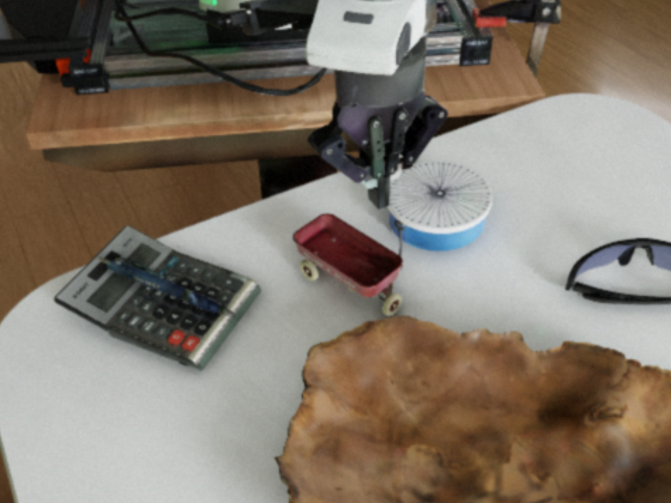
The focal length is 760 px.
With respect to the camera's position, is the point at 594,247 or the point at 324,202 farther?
the point at 324,202

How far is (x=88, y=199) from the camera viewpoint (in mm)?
1933

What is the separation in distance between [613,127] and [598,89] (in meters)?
1.517

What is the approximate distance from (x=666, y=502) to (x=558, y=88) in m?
1.949

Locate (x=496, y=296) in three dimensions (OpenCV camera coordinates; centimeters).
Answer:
(14.6, 4.1, 68.2)

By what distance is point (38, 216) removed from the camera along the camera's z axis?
188.8 cm

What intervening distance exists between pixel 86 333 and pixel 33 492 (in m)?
0.150

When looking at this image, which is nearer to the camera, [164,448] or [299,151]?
[164,448]

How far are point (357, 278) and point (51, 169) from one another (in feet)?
5.170

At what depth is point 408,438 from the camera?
0.567m

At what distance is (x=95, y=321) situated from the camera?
656 mm

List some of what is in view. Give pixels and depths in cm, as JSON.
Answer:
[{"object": "blue pen", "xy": [206, 303], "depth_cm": 65.6}, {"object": "calculator", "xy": [162, 324], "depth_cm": 65.2}, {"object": "red toy wagon", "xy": [368, 271], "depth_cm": 67.6}]

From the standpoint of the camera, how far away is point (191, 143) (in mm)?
906

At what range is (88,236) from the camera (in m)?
1.833

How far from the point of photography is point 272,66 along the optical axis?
921 mm

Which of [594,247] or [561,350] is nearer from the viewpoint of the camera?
[561,350]

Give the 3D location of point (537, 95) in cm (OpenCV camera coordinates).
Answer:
(24.7, -19.1, 91.8)

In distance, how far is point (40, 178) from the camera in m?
2.000
